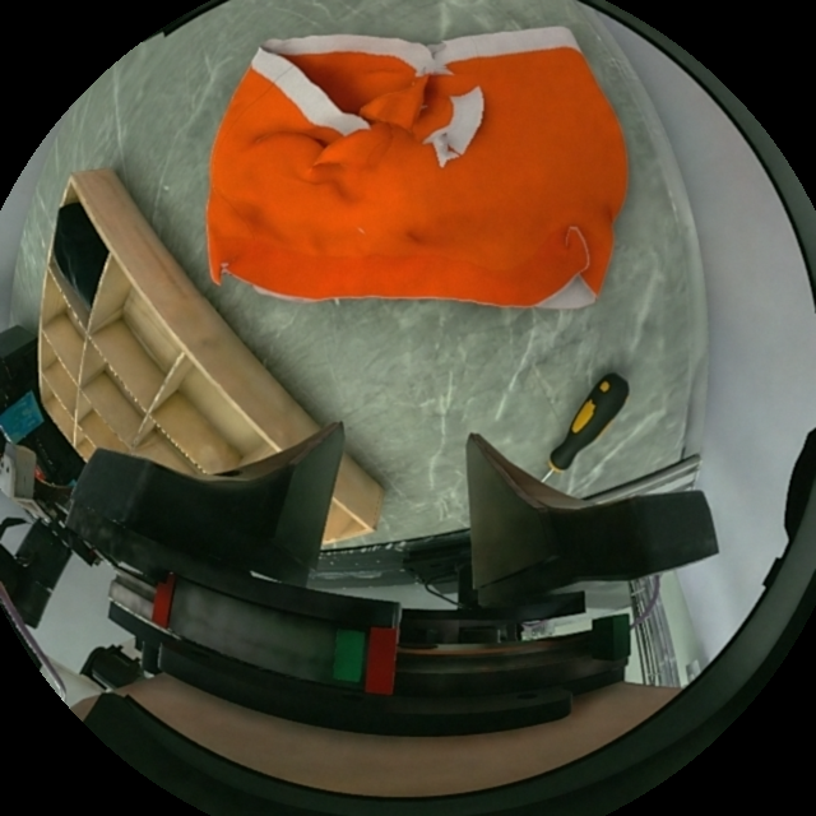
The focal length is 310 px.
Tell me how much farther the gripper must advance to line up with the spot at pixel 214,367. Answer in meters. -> approx. 0.054 m
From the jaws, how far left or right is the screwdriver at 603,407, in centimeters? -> 14.3 cm to the right
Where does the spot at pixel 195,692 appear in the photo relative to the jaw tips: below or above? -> below
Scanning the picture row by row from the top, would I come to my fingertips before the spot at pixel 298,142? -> nope
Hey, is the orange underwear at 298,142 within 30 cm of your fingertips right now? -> yep
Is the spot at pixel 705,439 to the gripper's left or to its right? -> right
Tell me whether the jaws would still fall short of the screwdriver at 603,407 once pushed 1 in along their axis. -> yep
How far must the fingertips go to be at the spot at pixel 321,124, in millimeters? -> approx. 167 mm
